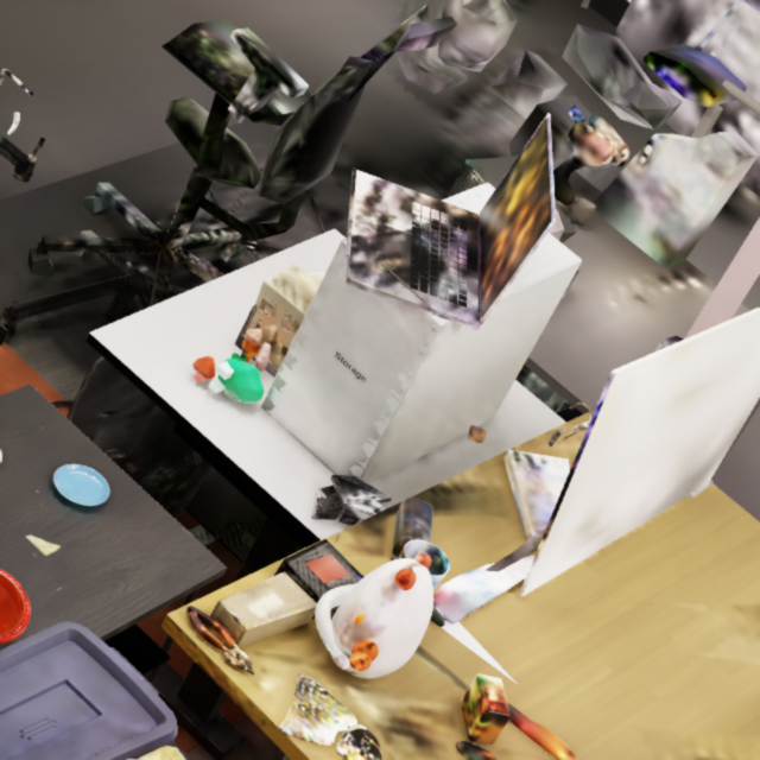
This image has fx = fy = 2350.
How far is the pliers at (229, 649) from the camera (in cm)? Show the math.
True size ≈ 15.5 cm
Edges: (187, 606), (253, 673)
Size in the image = sqrt((253 - 187)^2 + (673 - 606)^2) = 94 px
Depth = focal length * true size / size in the image = 2350 * 15.5 / 94 = 387.5 cm
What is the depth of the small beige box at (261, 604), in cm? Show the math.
True size ≈ 8.7 cm
Edges: (253, 585), (274, 634)
Size in the image = sqrt((274 - 253)^2 + (634 - 585)^2) = 53 px
Depth = focal length * true size / size in the image = 2350 * 8.7 / 53 = 385.8 cm
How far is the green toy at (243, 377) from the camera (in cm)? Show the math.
True size ≈ 9.9 cm
Edges: (216, 367), (263, 386)
Size in the image = sqrt((263 - 216)^2 + (386 - 367)^2) = 51 px
Depth = focal length * true size / size in the image = 2350 * 9.9 / 51 = 456.2 cm
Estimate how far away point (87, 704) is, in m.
3.40
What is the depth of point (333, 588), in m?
3.90
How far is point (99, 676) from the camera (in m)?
3.45
